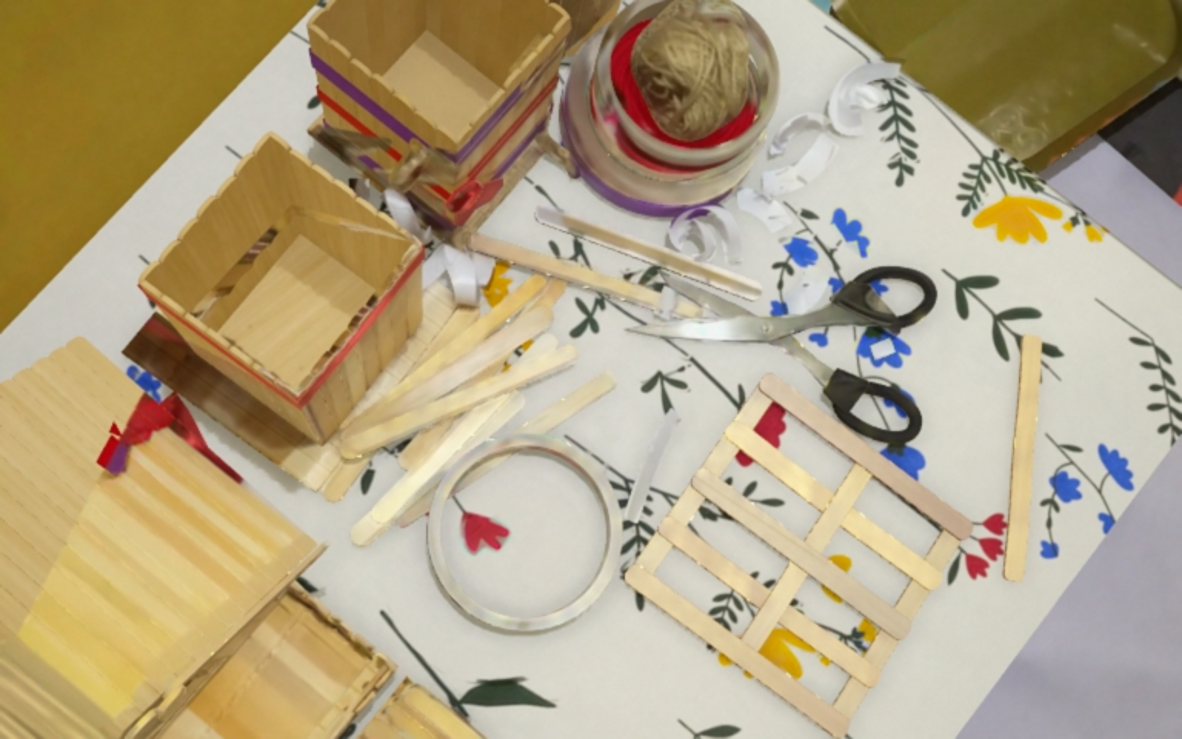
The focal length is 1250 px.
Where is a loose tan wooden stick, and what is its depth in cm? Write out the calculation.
Pixel: (1022, 478)
Endpoints: (1013, 581), (1032, 335)
Size in pixels = √((1032 − 1013)² + (581 − 335)²) = 247 px
Actual size ≈ 11.3 cm
Depth = focal length × actual size / size in pixels = 1250 × 11.3 / 247 = 57.2 cm
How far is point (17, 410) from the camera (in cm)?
41.6
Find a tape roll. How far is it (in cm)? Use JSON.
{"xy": [602, 93], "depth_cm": 53.2}
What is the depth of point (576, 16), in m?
0.536
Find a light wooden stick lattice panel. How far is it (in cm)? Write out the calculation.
Pixel: (788, 542)
Endpoints: (694, 474), (907, 633)
Size in pixels = √((907 − 694)² + (633 − 474)²) = 266 px
Actual size ≈ 11.4 cm
Depth = focal length × actual size / size in pixels = 1250 × 11.4 / 266 = 53.6 cm
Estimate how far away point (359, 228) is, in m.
0.460
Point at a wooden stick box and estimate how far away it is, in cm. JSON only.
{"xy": [350, 304], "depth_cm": 53.0}
